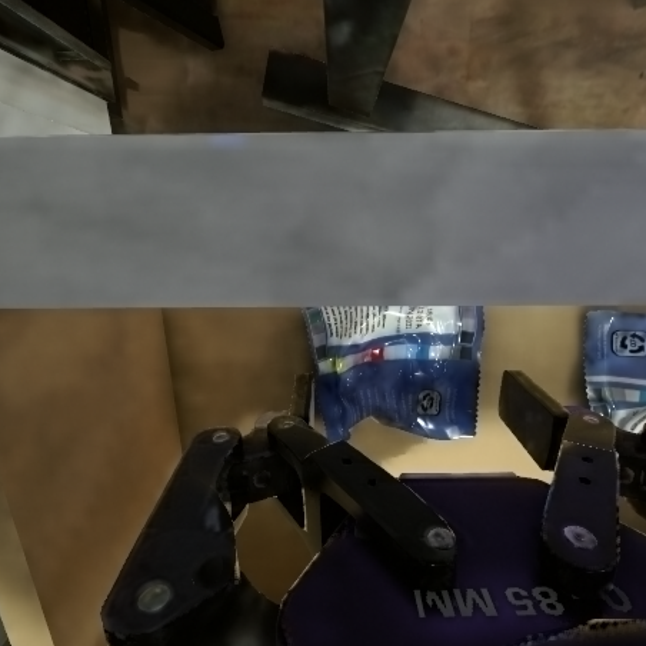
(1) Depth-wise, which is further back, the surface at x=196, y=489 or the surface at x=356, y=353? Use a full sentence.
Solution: Of the two, the surface at x=196, y=489 and the surface at x=356, y=353, the farther is the surface at x=356, y=353.
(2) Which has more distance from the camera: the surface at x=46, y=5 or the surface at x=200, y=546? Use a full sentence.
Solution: Between the surface at x=200, y=546 and the surface at x=46, y=5, the more distant from the lens is the surface at x=46, y=5.
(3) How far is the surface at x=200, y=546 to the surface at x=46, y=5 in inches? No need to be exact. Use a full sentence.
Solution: Taking depth into account, the surface at x=200, y=546 and the surface at x=46, y=5 are 32 inches apart.
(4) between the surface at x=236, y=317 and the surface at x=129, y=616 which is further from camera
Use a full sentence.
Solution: Between the surface at x=236, y=317 and the surface at x=129, y=616, the more distant from the lens is the surface at x=236, y=317.
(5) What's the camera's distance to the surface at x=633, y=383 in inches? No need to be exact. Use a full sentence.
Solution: The camera is separated from the surface at x=633, y=383 by 6 inches.
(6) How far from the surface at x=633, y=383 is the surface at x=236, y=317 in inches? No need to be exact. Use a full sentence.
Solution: From the surface at x=236, y=317 to the surface at x=633, y=383 it is 7 inches.
